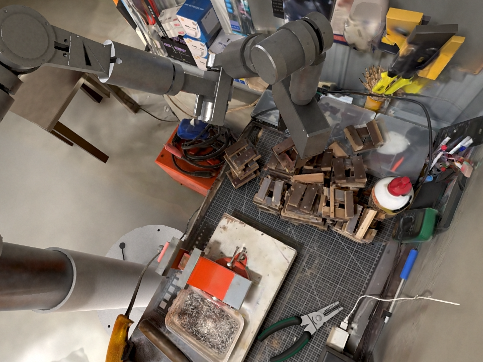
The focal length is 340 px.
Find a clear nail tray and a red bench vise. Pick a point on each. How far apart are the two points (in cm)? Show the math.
Clear nail tray: at (215, 323), depth ≈ 76.3 cm
Red bench vise: at (221, 286), depth ≈ 72.3 cm
Difference across the image ≈ 9.7 cm
Depth difference = 76.3 - 72.3 = 4.0 cm
Total distance = √(difference across the image² + depth difference²) = √(9.7² + 4.0²) = 10.5 cm
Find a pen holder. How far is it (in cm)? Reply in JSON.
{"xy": [440, 162], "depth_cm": 74.6}
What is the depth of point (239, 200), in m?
0.927
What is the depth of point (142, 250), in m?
1.446
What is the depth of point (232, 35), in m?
1.010
